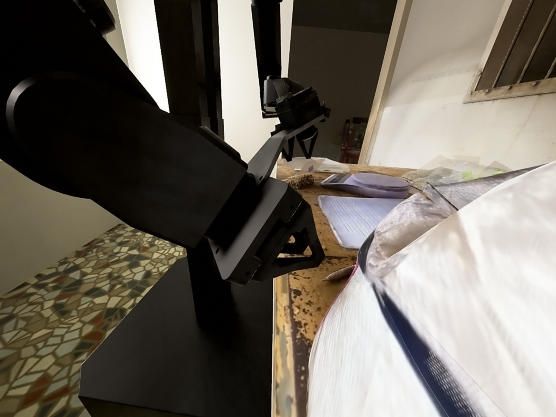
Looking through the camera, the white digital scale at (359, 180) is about 53 centimetres away.
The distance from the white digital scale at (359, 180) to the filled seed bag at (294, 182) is 18 centimetres.
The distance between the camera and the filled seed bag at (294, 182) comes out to 53 centimetres.
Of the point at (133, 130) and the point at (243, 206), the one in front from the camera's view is the point at (133, 130).
